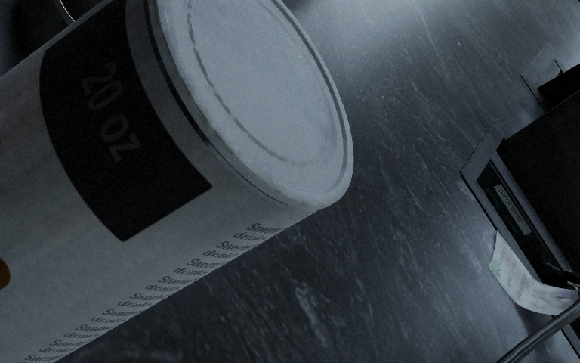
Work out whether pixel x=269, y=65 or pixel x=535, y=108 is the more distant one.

pixel x=535, y=108

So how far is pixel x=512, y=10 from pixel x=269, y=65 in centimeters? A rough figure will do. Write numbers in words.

ninety-one centimetres

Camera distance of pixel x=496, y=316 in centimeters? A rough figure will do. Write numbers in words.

eighty-four centimetres

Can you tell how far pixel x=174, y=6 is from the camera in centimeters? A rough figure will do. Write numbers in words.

thirty-one centimetres

